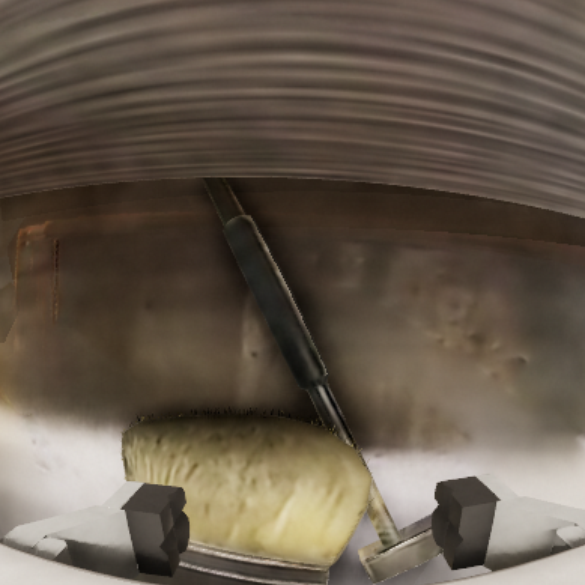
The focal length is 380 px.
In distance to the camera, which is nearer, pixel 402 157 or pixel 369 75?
pixel 369 75

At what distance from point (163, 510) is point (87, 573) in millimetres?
35

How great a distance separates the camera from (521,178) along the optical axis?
85mm

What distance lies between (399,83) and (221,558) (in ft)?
0.489

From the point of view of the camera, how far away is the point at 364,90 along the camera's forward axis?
6.7cm

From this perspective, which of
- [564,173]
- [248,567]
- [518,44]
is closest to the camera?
[518,44]

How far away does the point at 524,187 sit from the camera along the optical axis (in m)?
0.088

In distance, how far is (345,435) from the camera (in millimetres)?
126

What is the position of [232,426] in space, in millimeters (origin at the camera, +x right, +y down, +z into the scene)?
(-22, 48, 128)

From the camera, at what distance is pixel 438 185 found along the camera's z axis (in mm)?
96

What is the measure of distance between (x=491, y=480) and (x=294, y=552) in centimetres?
7.5

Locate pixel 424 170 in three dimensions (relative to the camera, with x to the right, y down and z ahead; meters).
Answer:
(0.034, -0.032, 0.090)

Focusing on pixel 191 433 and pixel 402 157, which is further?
pixel 191 433

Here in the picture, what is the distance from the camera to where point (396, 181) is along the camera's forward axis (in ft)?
0.317

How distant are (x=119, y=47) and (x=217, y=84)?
2.2 cm

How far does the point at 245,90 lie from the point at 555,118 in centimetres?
6.6

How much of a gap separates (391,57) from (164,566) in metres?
0.113

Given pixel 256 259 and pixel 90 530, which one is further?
pixel 256 259

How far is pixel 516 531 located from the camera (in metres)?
0.056

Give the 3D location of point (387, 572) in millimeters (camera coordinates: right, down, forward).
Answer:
(35, 104, 109)

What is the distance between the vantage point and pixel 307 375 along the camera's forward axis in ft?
0.423

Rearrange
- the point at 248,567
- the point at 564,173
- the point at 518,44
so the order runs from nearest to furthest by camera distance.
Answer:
1. the point at 518,44
2. the point at 564,173
3. the point at 248,567

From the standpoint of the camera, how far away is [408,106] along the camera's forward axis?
0.228ft
